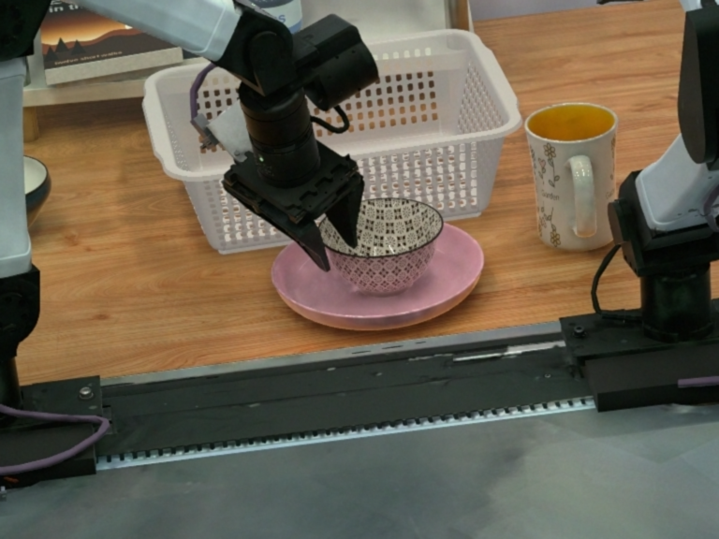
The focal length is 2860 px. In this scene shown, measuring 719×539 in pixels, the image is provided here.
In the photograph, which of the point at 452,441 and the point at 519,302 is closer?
the point at 452,441

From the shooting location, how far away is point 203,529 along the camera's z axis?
2334 mm

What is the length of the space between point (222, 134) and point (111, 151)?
0.421 metres

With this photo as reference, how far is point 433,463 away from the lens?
7.862 ft

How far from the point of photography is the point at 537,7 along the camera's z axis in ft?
10.664

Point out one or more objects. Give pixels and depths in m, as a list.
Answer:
- white mug (560, 160): 2.671 m
- white plastic bin (455, 44): 2.935 m

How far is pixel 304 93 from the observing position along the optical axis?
2.501 meters

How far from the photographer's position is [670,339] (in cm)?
249.4

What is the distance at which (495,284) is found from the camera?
2.677m

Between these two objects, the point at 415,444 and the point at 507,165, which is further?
the point at 507,165

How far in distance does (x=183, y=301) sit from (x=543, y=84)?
1.848ft

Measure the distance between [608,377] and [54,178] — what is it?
0.745m

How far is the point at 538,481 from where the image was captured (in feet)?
7.742

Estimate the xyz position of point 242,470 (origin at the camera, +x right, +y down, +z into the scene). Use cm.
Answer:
(-9.8, 16.9, 241.0)

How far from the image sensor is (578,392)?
2.476 meters

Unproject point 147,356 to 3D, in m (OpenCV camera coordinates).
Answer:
(-0.193, 0.080, 2.607)

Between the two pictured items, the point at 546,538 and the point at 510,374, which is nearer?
the point at 546,538

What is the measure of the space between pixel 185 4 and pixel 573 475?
0.510m
